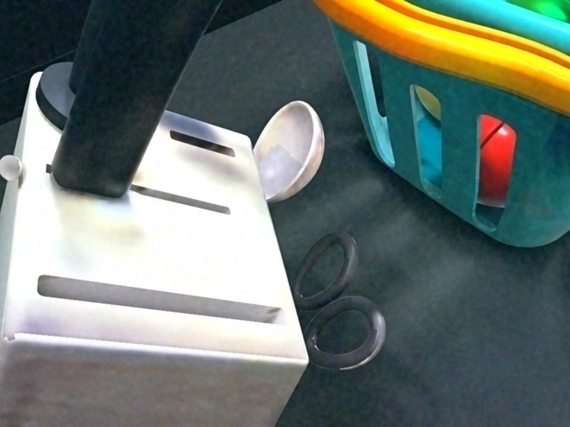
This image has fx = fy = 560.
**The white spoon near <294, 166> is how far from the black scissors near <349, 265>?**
Roughly 40 mm

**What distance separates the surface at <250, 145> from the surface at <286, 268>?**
Roughly 111 mm

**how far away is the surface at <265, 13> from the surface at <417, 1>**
Roughly 251 mm

